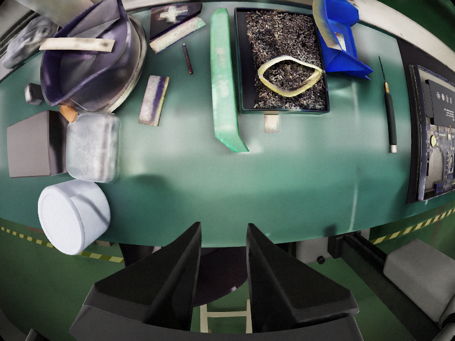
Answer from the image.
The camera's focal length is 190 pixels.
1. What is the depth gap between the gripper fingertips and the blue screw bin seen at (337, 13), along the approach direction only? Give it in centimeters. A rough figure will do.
16 cm from the fingertips.
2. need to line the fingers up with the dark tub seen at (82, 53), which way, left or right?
Left, no doubt.
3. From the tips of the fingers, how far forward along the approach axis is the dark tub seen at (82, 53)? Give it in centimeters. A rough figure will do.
Close to 13 cm.
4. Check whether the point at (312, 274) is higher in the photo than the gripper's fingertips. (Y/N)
N.
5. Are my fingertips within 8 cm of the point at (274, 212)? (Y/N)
N
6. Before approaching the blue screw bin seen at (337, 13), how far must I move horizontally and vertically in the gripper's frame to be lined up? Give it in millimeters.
You'd move 157 mm to the right and 212 mm up.
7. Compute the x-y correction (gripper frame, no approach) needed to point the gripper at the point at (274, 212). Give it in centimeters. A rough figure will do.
In the gripper's frame, pointing the fingers straight at the point at (274, 212) calls for a shift of 6 cm to the right and 6 cm down.
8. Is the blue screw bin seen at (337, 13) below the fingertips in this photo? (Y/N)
N.
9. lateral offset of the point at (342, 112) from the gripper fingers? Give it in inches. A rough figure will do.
My estimate is 6 in to the right.
